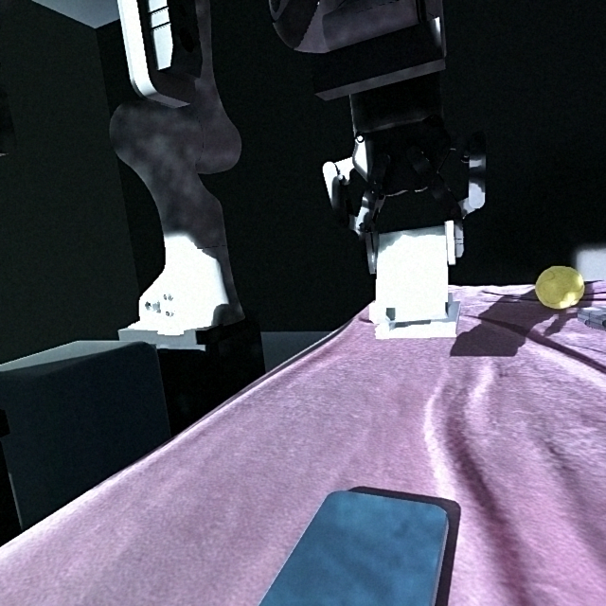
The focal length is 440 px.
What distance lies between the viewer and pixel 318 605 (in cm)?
19.2

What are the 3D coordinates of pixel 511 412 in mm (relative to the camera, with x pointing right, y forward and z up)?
(176, 374, -92)

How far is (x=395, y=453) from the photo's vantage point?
329 mm

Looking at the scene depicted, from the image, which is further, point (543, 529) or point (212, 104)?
point (212, 104)

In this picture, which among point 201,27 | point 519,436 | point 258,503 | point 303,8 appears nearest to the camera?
point 258,503

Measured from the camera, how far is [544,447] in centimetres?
31.5

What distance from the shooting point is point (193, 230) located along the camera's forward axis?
0.765 metres

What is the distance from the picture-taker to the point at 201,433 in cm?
39.4

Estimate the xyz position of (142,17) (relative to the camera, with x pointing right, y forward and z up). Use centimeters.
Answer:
(-4.5, 12.5, 8.0)

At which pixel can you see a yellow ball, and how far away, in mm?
(561, 278), 685 mm

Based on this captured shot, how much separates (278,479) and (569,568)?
0.173 m

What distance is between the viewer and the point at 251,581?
22.1 cm

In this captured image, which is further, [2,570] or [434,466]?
[434,466]

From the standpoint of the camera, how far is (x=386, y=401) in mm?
424

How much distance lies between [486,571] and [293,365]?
36.7cm

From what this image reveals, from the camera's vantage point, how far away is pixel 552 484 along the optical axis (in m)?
0.272

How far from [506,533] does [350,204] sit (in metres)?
0.288

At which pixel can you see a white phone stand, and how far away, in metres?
(421, 258), 0.391 metres

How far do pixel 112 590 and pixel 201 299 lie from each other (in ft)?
1.892
